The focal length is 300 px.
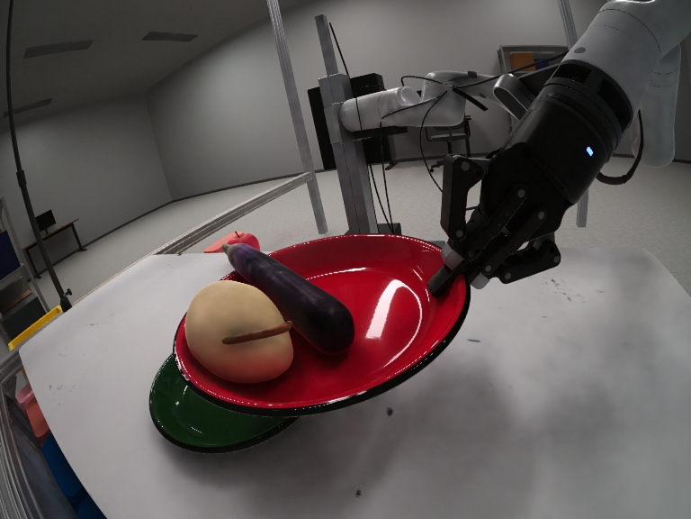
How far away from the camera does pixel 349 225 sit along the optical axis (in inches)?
41.65

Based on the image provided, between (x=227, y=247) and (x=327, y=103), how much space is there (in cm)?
74.4

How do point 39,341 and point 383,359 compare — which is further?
point 39,341

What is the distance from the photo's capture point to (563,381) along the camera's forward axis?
0.23 metres

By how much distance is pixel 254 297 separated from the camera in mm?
199

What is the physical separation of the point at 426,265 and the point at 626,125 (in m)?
0.21

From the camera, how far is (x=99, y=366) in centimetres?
38.2

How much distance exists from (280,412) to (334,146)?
921 mm

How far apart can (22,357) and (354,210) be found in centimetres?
112.1

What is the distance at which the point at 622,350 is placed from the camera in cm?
22.5

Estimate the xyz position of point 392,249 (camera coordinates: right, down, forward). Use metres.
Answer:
(0.049, -0.011, 0.313)

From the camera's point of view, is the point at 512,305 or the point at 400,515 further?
the point at 512,305

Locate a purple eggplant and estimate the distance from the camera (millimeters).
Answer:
(300, 300), 208 millimeters

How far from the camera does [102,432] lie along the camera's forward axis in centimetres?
25.2

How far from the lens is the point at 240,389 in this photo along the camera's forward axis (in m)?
0.19

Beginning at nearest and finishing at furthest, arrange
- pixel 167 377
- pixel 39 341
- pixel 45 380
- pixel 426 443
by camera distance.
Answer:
pixel 426 443 < pixel 167 377 < pixel 45 380 < pixel 39 341

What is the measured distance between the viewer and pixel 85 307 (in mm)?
632

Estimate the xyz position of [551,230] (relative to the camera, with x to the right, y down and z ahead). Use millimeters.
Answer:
(161, -23, 198)
